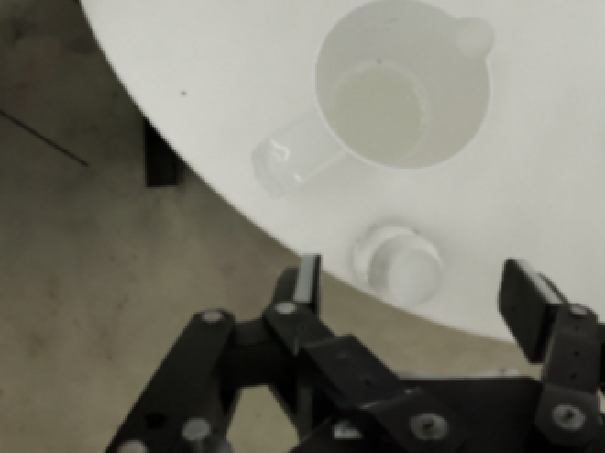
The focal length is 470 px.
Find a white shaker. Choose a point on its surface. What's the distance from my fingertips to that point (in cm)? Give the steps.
Where the fingertips would meet: pixel (410, 272), depth ≈ 17.2 cm
White shaker: pixel (402, 261), depth ≈ 21.8 cm
Forward = object depth - fingertip depth = 21.8 - 17.2 = 4.6 cm
Right of the fingertips ≈ 0.4 cm
Down from the fingertips ≈ 0.0 cm
Distance = √(forward² + right² + down²) = √(4.6² + 0.4² + 0.0²) = 4.6 cm
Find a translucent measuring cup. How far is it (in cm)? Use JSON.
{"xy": [382, 88], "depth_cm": 28.2}
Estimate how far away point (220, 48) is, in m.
0.28
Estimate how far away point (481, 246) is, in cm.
29.0
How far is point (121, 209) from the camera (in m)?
0.99
